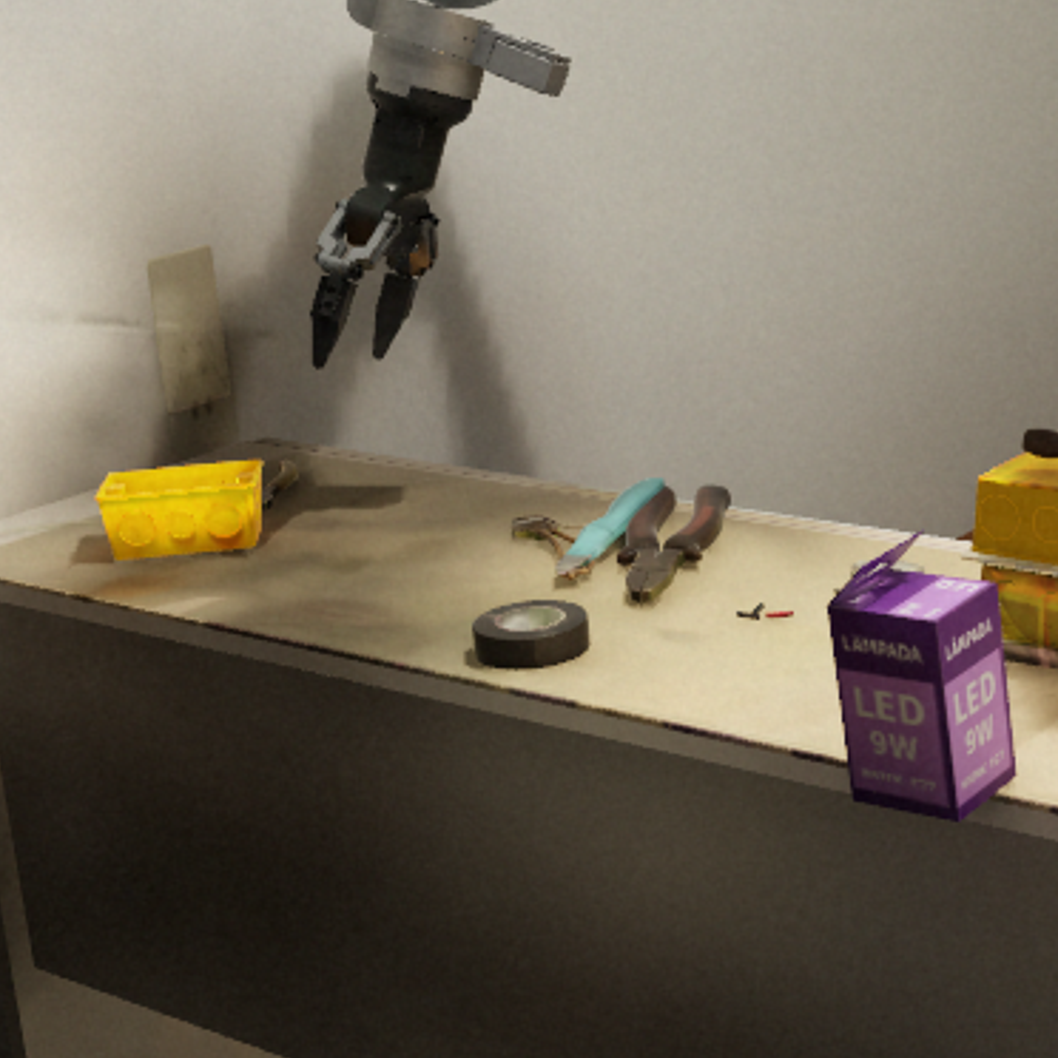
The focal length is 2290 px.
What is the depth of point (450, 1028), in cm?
144.3
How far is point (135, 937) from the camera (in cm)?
162.1
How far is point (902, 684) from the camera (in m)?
1.045
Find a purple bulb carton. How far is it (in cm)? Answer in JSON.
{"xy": [902, 681], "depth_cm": 104.5}
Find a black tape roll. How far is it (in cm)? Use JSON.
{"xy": [521, 641], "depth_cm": 128.8}
